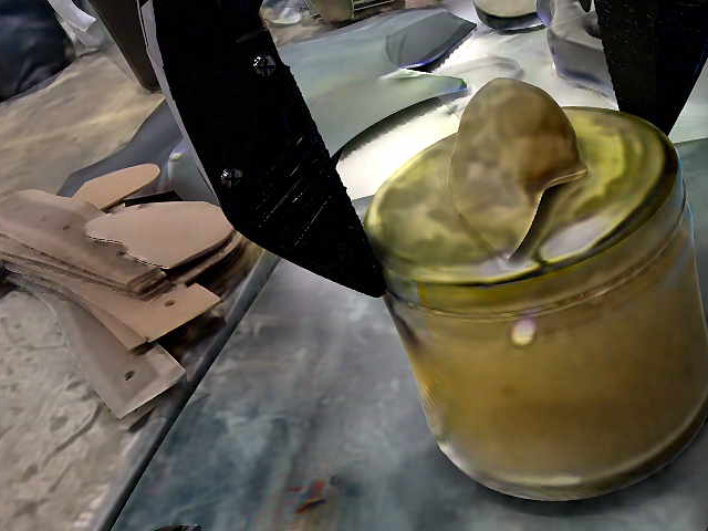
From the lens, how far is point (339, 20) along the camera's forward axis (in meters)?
0.754

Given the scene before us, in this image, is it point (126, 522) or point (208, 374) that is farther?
point (208, 374)

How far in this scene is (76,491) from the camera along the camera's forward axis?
1.013 feet

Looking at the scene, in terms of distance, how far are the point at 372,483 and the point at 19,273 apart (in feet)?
0.857

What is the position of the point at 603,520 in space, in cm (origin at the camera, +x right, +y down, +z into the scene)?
(6.7, 6.8, 22.3)

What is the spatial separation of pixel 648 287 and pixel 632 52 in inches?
2.54

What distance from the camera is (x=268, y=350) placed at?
337mm

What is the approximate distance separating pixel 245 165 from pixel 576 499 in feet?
0.416

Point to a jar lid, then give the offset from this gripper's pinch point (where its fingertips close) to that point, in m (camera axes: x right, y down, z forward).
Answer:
(551,189), offset (0.031, -0.068, 0.036)

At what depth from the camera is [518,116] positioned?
21.3cm

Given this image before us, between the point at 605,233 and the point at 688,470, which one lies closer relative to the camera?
the point at 605,233

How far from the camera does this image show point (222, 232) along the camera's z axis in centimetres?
39.0

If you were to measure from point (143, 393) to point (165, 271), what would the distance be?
0.243ft

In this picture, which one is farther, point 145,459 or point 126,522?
point 145,459

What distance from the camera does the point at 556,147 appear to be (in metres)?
0.212

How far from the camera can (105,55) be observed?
39.21 inches

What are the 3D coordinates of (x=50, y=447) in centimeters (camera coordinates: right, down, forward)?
(-12.0, 7.2, 33.7)

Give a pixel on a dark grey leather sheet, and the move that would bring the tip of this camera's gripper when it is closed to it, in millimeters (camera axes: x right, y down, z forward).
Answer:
(362, 83), offset (-14, -171, 389)

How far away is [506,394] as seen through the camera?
0.207 m
